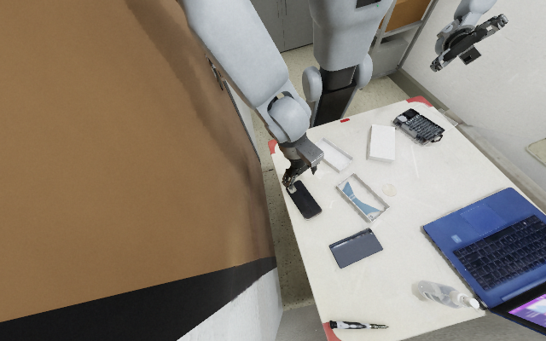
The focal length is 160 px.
- how far away is the clear spray bottle located at (433,289) from the camera in this shot
1: 16.3in 2: 35.1in
- 1
- Would you say the black phone case located at (308,207) lies more than 18in from where the camera is?
1: Yes 2: No
- 1
- Let me know whether the open white box located at (332,158) is farther from the camera than 42in.
1: Yes 2: No
- 2
- The surface at (382,269): how much farther than the surface at (203,291)?
1: 7.9in 2: 15.9in 3: 11.2in
- 1
- Could you estimate how far the black screwdriver bit case located at (420,131) is from the camera?
1: 97.2in 2: 25.8in 3: 50.1in
- 2
- distance the clear spray bottle located at (433,289) and the black phone case located at (308,207)
1: 14.9in 2: 8.7in
- 1
